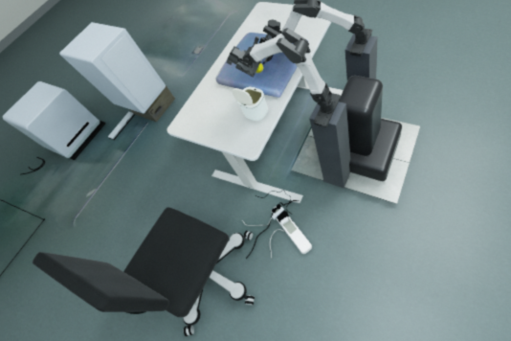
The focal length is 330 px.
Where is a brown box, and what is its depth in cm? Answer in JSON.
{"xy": [151, 115], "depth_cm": 285.7}
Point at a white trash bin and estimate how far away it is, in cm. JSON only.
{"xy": [252, 95], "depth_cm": 180.4}
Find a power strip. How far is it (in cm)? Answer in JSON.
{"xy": [284, 223], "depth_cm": 213.2}
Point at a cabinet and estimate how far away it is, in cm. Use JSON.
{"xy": [103, 53], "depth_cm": 231.1}
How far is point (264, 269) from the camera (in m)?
2.034
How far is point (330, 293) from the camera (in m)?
1.884
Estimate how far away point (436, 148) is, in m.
2.237
